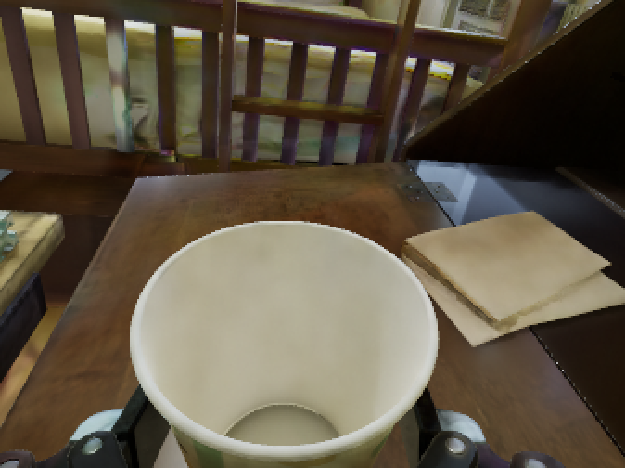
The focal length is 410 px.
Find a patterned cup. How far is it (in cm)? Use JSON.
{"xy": [243, 329], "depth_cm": 17.3}
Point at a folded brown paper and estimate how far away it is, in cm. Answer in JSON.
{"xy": [501, 279], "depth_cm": 31.1}
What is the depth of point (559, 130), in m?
0.536
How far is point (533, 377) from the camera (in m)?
0.251
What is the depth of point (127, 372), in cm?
25.5
